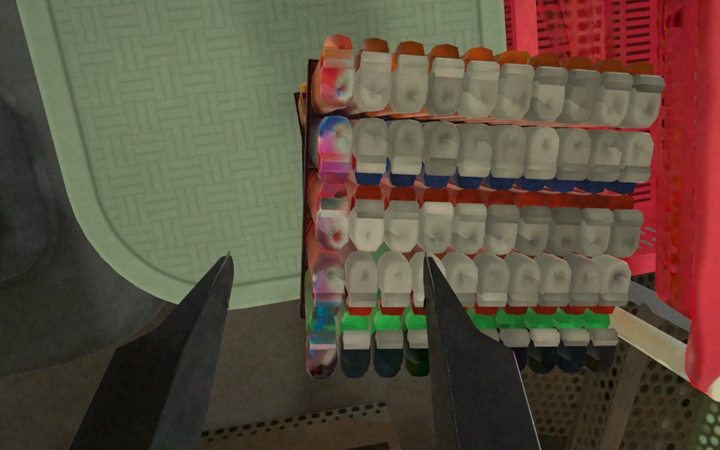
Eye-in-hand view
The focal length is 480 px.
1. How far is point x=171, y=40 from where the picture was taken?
I'd say 37.4 centimetres.
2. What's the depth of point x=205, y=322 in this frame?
9.8 centimetres or so.
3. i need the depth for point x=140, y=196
That's 39.4 centimetres.
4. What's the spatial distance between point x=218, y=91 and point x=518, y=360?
Somewhere around 30.9 centimetres.
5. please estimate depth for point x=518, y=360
Depth: 18.9 centimetres.
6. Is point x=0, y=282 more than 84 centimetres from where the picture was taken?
Nope
